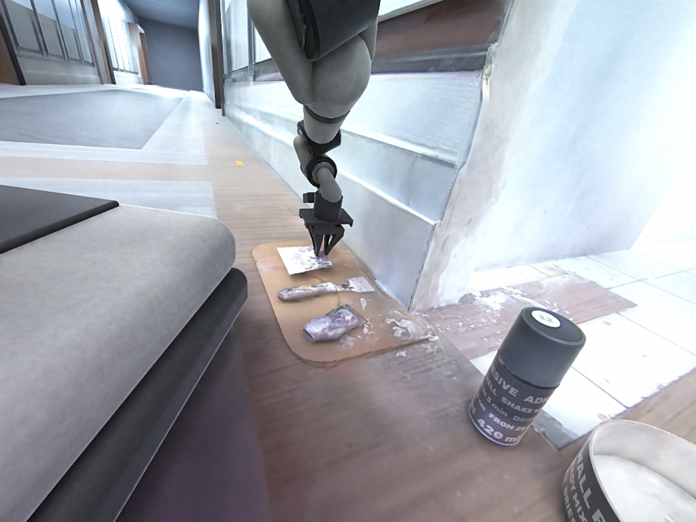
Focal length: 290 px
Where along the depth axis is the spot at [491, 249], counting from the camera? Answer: About 0.730 m.
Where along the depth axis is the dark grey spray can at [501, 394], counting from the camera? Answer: About 0.321 m.
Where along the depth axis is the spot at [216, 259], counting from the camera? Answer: About 0.333 m.
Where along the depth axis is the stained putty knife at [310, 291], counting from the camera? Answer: About 0.543 m.
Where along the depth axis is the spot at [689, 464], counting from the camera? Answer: About 0.302 m.
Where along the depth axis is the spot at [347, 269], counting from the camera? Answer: About 0.666 m.
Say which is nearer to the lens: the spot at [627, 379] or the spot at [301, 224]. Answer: The spot at [627, 379].
